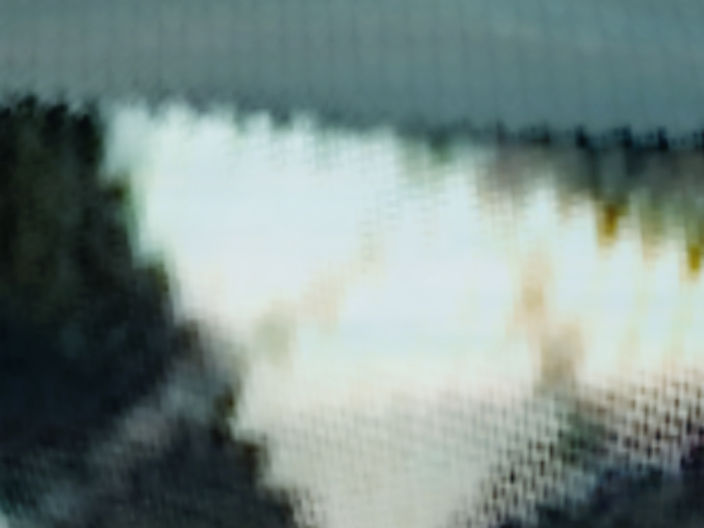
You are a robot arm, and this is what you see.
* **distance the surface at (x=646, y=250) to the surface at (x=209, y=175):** 0.020 metres
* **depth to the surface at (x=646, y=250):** 0.066 metres
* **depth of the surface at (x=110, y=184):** 0.066 metres
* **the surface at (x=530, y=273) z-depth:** 0.066 metres
